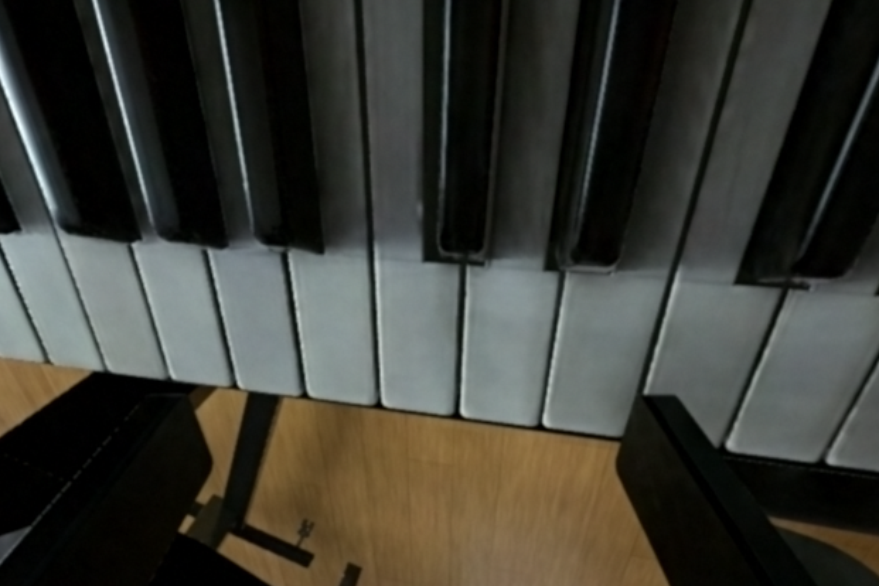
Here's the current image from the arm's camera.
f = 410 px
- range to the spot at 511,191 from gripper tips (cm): 4.8
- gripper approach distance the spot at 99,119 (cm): 3.6
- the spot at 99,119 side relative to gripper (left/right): left
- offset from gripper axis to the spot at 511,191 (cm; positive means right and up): 2.1, 3.9
